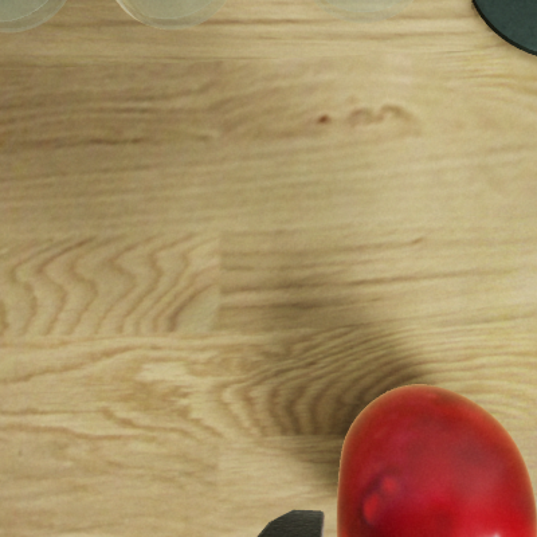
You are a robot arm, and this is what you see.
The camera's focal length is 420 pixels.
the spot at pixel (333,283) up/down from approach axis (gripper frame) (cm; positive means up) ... 8.9
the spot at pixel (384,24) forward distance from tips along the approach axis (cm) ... 7.6
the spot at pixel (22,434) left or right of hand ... left
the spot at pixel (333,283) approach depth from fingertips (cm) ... 7.8
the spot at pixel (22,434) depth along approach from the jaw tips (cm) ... 7.8
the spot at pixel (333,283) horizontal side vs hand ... left
